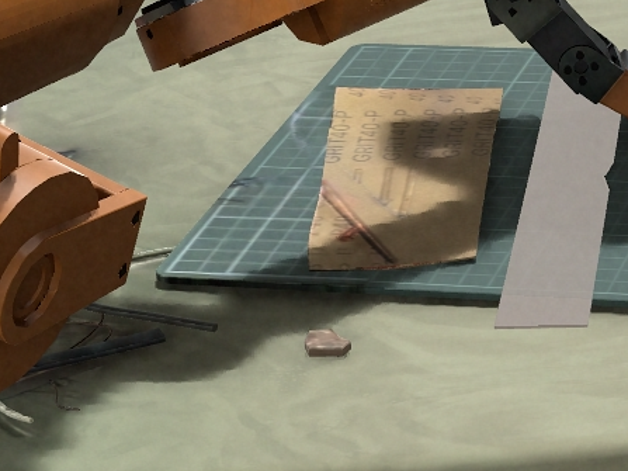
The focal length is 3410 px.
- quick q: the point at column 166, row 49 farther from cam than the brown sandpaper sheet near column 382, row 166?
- nope
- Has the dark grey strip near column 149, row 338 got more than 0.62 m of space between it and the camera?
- yep
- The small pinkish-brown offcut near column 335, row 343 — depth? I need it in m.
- roughly 1.3 m
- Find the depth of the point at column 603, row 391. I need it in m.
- roughly 1.3 m
